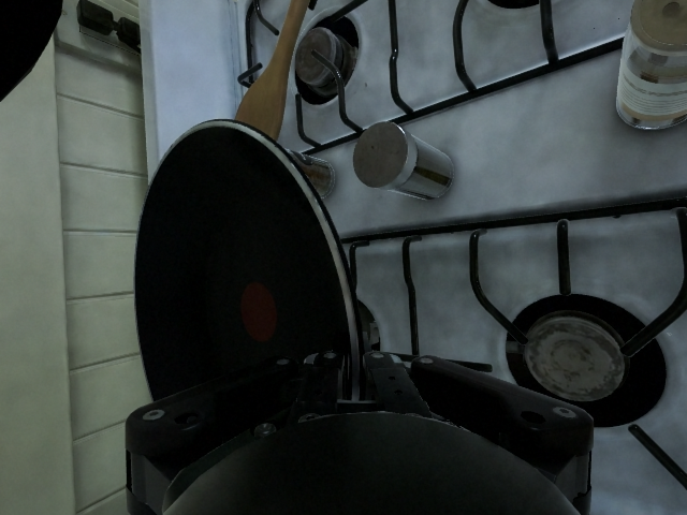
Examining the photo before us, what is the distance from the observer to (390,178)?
8.75 inches

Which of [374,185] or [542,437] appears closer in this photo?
[542,437]

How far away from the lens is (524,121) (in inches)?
9.95

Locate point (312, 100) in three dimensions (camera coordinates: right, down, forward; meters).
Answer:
(-0.045, -0.233, 0.490)

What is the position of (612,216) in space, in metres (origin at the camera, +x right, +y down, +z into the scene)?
(0.181, -0.028, 0.223)

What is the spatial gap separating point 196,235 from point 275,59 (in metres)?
0.212

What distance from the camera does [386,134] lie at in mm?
223

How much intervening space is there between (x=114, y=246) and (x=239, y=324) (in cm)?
28.0

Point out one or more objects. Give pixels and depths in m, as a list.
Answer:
- burner cap (582, 370): 0.242 m
- wooden utensil (267, 94): 0.373 m
- shaker (432, 178): 0.254 m
- stove grate (563, 249): 0.217 m

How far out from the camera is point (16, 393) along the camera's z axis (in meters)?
0.340

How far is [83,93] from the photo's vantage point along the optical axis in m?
0.423

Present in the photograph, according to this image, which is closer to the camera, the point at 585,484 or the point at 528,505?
the point at 528,505

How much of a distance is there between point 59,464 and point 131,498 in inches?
16.14

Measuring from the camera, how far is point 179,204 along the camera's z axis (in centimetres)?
28.4

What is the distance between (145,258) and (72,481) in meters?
0.285

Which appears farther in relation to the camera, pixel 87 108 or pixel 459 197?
pixel 87 108

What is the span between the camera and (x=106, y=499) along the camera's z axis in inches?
16.30

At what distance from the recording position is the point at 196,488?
0.043 m
